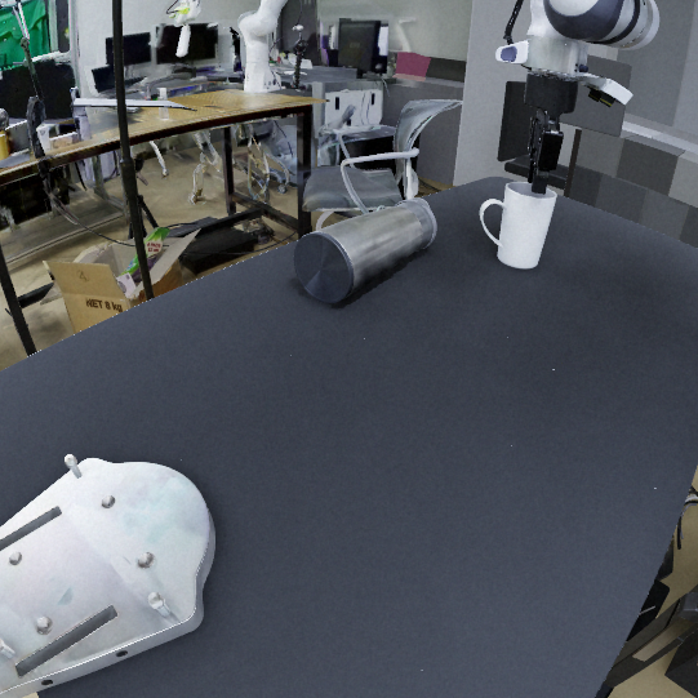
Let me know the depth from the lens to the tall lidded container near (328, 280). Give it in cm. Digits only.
61.3
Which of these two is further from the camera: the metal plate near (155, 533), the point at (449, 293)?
point at (449, 293)
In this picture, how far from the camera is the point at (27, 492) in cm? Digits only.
37.5
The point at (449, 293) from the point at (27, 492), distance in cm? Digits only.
58.0
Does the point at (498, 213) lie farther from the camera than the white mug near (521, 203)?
Yes
